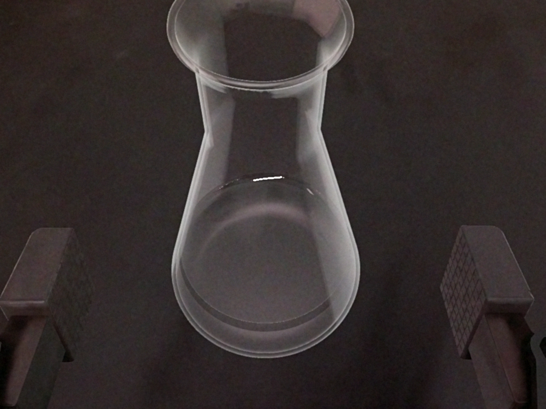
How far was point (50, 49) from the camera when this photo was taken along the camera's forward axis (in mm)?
340

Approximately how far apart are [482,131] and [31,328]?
0.276 meters

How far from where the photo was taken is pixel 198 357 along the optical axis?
0.238 meters

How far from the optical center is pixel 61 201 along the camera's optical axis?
0.921ft

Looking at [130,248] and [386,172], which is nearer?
[130,248]

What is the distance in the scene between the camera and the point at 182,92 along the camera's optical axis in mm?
321

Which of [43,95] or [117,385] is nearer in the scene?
[117,385]

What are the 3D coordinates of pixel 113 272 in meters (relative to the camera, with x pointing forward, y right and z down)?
(0.260, -0.076, 0.033)

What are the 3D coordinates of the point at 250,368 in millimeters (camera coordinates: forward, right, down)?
(236, -10, 71)

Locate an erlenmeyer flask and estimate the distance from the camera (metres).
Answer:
(267, 163), 0.153 metres

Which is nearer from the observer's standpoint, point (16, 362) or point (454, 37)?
point (16, 362)

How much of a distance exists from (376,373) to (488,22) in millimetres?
246

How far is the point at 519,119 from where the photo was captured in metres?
0.311

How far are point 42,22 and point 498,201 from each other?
301mm

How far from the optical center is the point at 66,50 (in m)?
0.340

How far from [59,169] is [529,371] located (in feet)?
0.864

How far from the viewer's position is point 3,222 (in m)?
0.274

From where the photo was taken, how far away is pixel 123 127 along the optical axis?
0.307 metres
